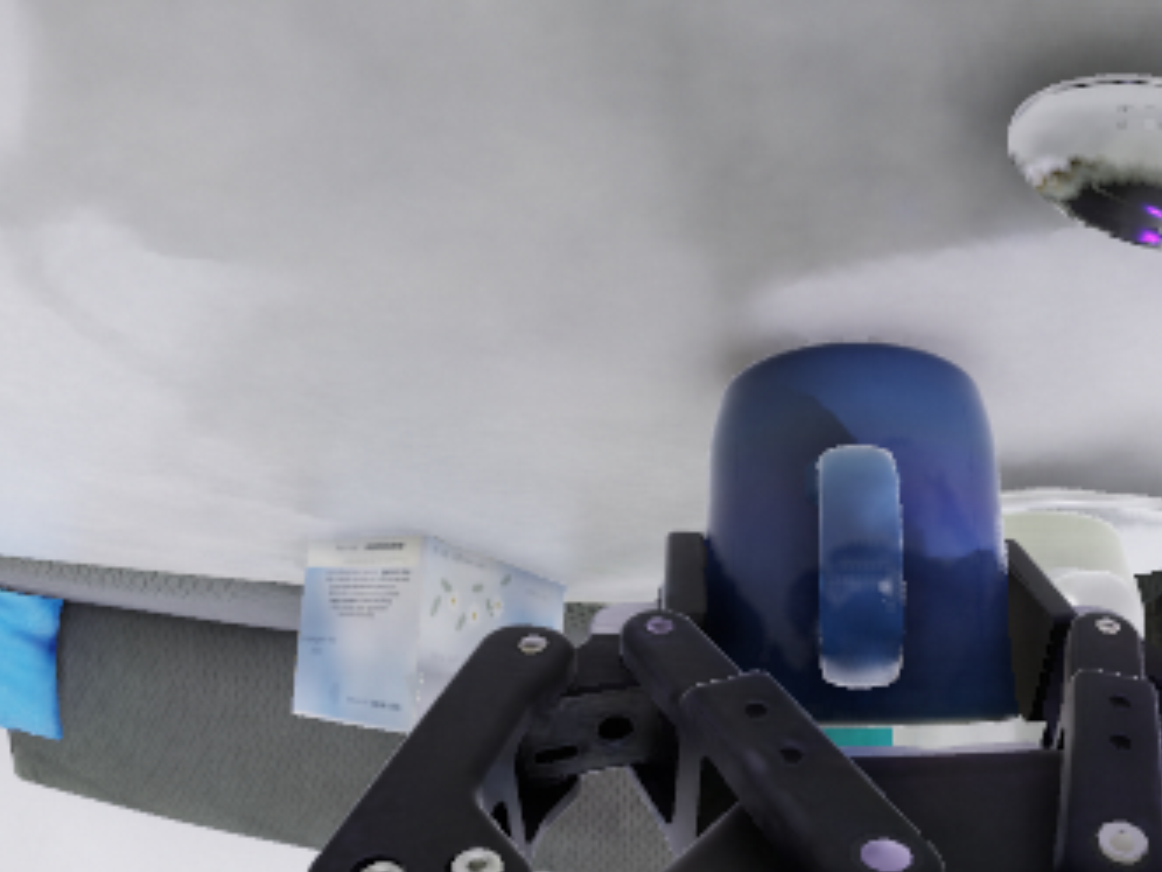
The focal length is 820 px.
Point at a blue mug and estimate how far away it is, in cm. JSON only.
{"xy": [803, 562], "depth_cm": 13.1}
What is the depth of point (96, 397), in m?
0.174
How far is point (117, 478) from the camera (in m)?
0.251
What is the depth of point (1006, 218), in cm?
10.4
